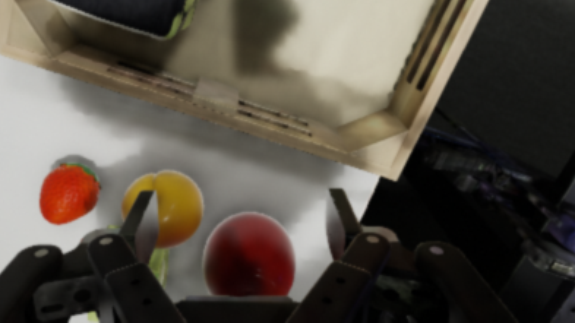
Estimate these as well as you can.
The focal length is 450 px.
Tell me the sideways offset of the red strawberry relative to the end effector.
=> 12.9cm to the left
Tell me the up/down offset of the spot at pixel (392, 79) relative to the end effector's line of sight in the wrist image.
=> 2.1cm up
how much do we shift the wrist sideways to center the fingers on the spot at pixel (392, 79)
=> 11.1cm to the right
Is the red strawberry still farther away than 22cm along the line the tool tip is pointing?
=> nope
